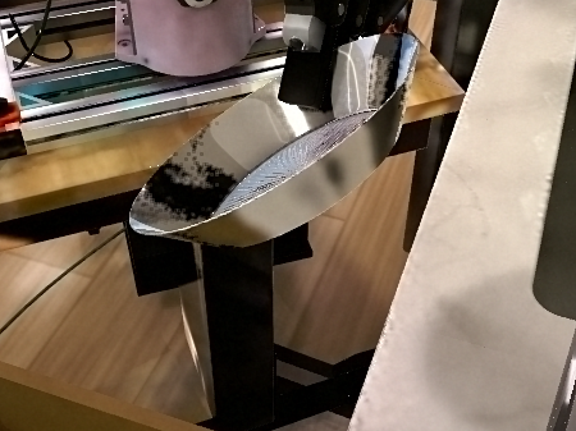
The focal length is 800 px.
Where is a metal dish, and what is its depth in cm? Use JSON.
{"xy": [265, 150], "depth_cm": 36.6}
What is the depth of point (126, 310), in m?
1.67
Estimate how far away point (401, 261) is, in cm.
178.3
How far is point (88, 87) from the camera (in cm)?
97.7
